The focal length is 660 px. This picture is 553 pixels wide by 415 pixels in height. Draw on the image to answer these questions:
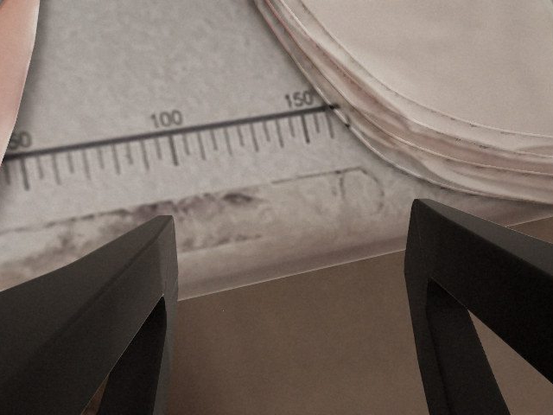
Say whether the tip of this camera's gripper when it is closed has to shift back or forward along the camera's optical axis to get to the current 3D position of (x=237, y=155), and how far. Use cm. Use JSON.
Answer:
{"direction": "forward", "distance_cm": 12.9}

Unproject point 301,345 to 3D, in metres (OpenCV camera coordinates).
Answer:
(0.038, 0.212, 1.021)

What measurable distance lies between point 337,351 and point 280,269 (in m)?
0.820

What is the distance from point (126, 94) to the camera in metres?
0.232

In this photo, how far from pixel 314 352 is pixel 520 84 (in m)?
0.803

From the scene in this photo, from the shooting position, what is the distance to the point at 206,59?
0.243 metres

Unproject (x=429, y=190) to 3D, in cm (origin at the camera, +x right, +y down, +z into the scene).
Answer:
(6.0, -0.7, 26.0)

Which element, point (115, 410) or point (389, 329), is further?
point (389, 329)

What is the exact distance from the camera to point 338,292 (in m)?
1.052

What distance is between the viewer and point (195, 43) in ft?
0.796

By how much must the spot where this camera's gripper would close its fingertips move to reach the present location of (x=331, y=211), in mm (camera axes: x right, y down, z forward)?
(18, -4, 136)

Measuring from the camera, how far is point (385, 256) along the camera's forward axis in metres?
1.085

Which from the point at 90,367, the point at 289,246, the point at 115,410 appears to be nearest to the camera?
the point at 90,367

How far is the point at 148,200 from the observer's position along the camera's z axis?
229 millimetres

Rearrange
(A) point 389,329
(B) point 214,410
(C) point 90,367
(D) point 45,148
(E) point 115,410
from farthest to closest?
(A) point 389,329 → (B) point 214,410 → (D) point 45,148 → (E) point 115,410 → (C) point 90,367

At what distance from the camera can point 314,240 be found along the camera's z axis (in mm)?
245

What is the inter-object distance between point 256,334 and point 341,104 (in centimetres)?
78.8

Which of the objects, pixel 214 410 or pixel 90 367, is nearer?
pixel 90 367

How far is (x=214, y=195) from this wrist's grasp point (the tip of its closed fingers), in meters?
0.127

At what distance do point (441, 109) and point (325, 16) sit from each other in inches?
2.27

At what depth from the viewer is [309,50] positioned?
0.250 m

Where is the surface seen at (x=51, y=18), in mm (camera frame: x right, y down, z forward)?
(-79, -66, 229)

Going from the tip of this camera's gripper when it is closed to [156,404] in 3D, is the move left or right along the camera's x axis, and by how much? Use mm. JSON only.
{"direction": "left", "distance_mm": 19}

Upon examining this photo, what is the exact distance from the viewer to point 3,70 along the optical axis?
211 millimetres

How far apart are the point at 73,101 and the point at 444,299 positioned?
0.167m

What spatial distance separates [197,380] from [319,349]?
0.639ft

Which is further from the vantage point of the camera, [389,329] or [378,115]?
[389,329]
